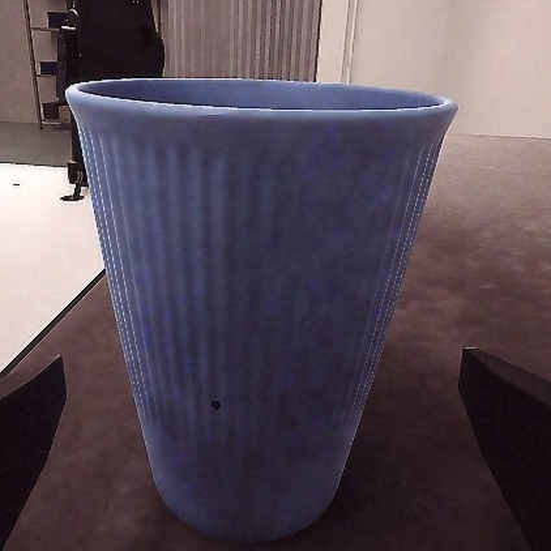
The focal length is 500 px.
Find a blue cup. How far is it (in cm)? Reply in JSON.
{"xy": [255, 411], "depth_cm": 10.2}
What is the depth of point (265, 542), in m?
0.126
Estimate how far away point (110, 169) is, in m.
0.089
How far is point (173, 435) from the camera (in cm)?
11.3
